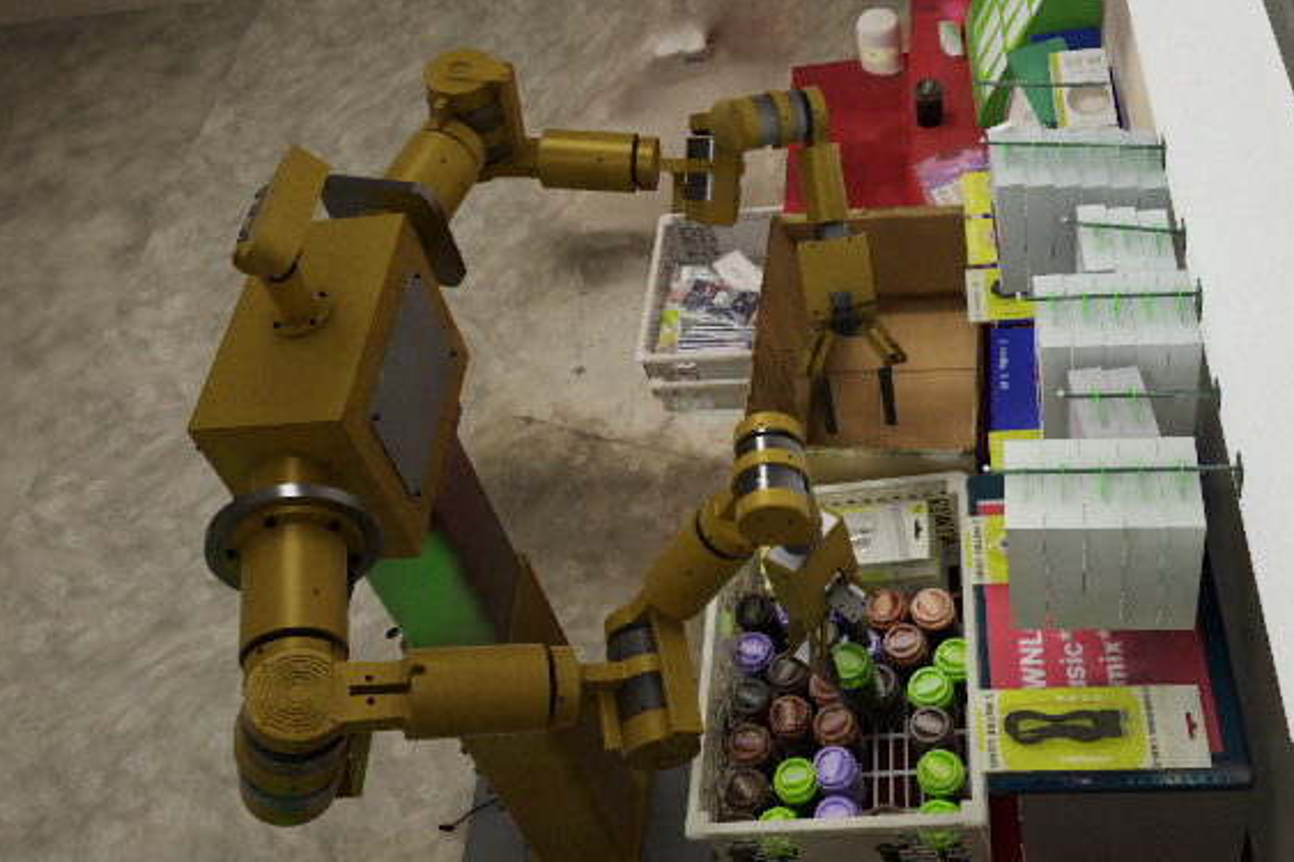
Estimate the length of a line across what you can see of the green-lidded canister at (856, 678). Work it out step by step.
Actual span ~ 7.9 cm
Opposite edges: (854, 643), (858, 712)
Span in the image = sqrt((858 - 854)**2 + (712 - 643)**2) = 69 px
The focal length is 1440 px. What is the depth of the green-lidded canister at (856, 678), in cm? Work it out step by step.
Distance from the camera = focal length * actual span / span in the image = 1440 * 7.9 / 69 = 164.9 cm
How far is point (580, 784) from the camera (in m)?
2.212
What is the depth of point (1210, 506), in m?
1.650
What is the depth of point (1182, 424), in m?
1.445
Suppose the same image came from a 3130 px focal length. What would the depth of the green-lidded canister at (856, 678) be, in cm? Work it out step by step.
Distance from the camera = focal length * actual span / span in the image = 3130 * 7.9 / 69 = 358.4 cm
